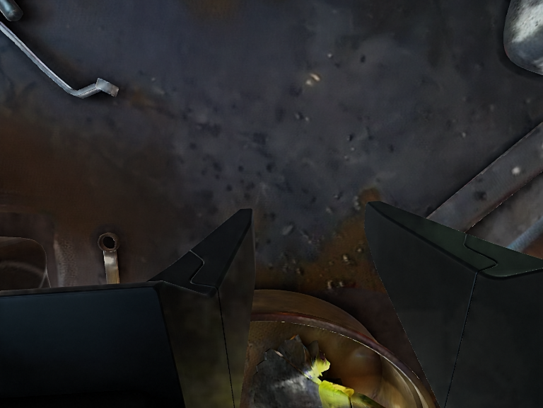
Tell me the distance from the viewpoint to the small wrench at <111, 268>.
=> 0.240 m
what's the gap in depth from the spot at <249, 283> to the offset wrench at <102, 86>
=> 0.126 m
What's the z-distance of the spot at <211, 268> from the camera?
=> 0.068 m
